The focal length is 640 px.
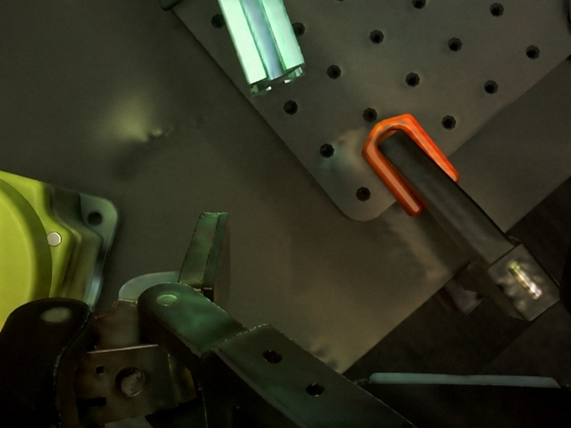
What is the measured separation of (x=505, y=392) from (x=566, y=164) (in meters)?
0.234

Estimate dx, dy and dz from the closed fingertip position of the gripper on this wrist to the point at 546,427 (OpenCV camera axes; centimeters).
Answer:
(0.9, 2.6, -8.2)

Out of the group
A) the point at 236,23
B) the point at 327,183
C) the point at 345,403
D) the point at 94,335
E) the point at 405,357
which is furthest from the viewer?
the point at 405,357

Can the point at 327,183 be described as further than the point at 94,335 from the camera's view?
Yes

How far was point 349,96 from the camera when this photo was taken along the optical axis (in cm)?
28.9

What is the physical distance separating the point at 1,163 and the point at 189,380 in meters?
0.217

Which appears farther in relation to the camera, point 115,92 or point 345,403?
point 115,92

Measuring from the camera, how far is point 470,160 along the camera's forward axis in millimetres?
302

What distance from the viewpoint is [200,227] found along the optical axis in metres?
0.146

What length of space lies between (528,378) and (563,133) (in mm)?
231

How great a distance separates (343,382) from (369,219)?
202 millimetres

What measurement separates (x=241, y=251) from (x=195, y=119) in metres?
0.065

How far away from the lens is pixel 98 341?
111 millimetres

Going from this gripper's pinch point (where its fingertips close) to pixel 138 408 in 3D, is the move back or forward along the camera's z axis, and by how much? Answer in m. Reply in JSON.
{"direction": "back", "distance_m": 0.057}

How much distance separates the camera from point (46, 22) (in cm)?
29.9

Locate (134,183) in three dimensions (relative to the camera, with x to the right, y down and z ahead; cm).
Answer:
(-7.0, -1.4, 29.7)

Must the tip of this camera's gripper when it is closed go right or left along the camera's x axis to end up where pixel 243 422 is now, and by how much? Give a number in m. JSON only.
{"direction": "left", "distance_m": 0.034}

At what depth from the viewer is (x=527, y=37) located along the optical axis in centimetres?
29.3

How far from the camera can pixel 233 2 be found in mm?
264

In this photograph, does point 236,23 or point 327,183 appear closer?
point 236,23

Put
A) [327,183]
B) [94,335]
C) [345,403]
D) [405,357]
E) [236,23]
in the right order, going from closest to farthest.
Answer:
1. [345,403]
2. [94,335]
3. [236,23]
4. [327,183]
5. [405,357]

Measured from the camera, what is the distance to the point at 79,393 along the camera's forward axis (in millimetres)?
112

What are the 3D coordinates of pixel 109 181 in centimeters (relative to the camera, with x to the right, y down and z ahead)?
(-8.1, -1.5, 29.7)

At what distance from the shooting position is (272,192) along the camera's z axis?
0.299m

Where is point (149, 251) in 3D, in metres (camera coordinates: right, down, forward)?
(-0.063, 0.017, 0.296)

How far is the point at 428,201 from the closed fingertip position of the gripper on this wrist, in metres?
0.099

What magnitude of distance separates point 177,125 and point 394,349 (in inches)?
36.22
